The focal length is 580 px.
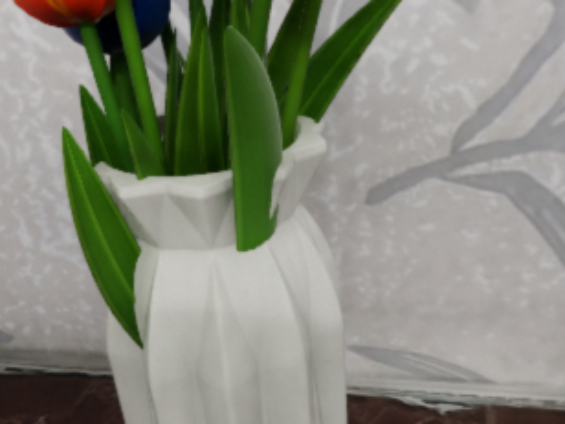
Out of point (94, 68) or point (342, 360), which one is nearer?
point (94, 68)

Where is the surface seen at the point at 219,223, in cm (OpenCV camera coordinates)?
(-1.6, 0.3, 14.7)

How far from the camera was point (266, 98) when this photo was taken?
11.5 cm

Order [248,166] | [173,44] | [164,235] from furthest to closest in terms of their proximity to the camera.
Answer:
1. [173,44]
2. [164,235]
3. [248,166]

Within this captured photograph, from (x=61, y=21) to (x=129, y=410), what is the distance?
11.9 centimetres

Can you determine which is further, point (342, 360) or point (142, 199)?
point (342, 360)

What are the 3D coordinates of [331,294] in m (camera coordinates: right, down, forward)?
(0.014, 0.024, 0.176)

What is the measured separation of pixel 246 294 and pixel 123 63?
0.077m

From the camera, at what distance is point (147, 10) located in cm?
15.6

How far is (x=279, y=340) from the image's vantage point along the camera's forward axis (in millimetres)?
162

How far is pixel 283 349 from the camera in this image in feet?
0.535

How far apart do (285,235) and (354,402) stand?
0.266m

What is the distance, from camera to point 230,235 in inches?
6.01

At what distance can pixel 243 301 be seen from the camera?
6.21 inches

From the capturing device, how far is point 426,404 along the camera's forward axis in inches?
15.52

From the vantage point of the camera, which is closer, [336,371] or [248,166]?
[248,166]

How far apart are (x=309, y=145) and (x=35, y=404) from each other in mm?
354

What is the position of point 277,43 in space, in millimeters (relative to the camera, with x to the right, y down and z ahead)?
(-1, -51, 173)

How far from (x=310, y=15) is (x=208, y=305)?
81 mm

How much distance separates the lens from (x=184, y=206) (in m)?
0.141

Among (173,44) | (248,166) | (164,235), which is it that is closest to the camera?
(248,166)

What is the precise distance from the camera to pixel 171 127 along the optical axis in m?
0.173
